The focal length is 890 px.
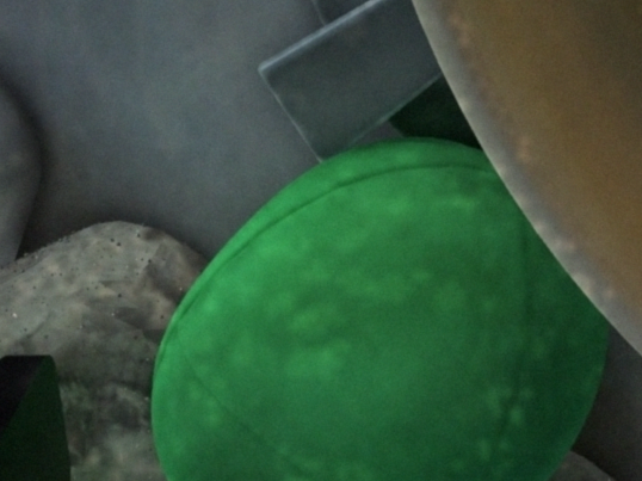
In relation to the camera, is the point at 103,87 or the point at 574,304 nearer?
the point at 574,304

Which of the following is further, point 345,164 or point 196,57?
point 196,57

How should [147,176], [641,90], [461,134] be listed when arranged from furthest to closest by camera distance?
[147,176] → [461,134] → [641,90]

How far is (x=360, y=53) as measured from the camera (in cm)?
12.1

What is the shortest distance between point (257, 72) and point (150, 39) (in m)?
0.022

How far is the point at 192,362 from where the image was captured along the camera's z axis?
11.7 centimetres

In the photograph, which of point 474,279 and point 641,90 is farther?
point 474,279

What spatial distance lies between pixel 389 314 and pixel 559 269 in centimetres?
2.4

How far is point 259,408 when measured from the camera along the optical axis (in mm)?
112

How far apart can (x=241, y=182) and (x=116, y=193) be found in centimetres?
3.1

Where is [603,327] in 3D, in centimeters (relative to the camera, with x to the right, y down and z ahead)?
(3.9, 1.2, 12.3)

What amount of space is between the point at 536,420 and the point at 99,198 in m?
0.110

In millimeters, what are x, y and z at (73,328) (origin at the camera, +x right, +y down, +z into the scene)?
(-44, 16, 159)

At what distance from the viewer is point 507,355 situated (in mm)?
108

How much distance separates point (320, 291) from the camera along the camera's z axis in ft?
0.359

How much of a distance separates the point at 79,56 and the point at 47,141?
22 millimetres

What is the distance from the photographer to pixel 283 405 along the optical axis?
0.362ft

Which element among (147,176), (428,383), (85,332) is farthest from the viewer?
(147,176)

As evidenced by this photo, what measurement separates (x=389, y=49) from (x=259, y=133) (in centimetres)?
5.0

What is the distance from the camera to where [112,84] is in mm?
173

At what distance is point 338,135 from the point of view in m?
0.128

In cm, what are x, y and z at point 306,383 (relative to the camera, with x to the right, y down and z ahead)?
(-0.2, 1.7, 10.9)

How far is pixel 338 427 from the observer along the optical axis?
0.109 meters
